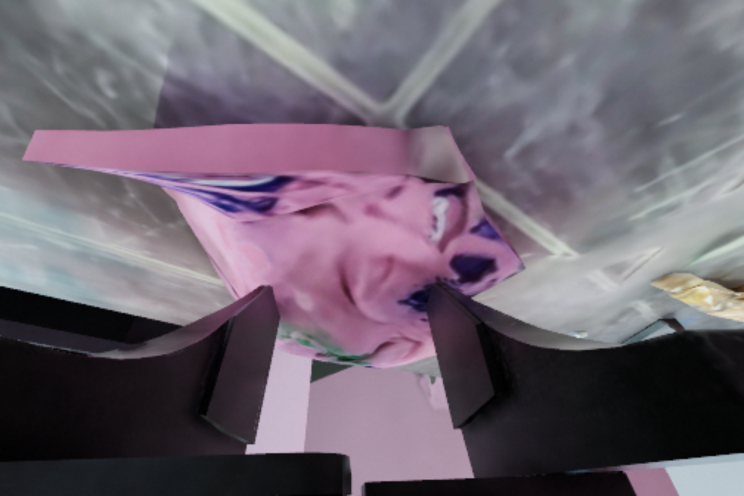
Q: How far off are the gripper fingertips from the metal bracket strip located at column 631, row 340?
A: About 10.9 inches
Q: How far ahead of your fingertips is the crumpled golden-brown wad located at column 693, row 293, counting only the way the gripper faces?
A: About 0.6 inches
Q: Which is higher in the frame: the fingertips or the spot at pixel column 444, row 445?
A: The fingertips
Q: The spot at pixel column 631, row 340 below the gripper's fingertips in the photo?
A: Yes
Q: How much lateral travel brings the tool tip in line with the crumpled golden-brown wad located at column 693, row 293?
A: 8.9 inches to the right
